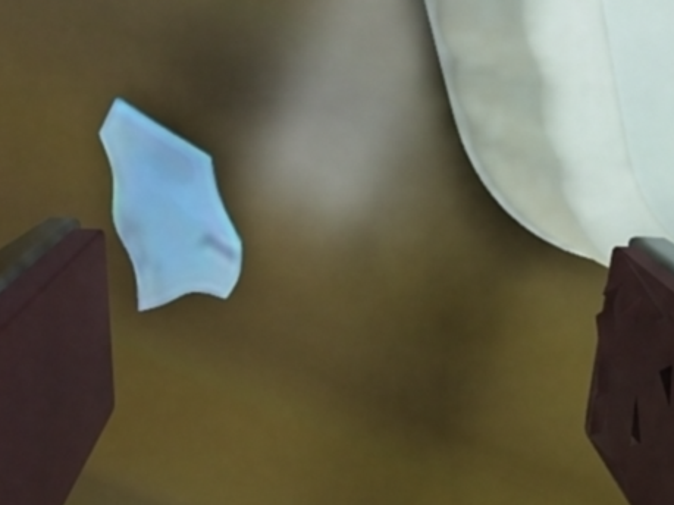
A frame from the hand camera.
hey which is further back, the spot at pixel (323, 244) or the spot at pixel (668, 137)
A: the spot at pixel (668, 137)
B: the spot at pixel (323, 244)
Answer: B
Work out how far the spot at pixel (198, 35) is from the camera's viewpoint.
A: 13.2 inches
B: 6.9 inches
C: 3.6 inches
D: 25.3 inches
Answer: B
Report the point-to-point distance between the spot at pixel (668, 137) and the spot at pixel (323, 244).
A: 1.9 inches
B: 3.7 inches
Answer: B
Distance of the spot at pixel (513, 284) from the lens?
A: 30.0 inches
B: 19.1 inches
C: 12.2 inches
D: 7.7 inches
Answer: D
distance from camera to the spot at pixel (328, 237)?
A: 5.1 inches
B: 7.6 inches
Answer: B
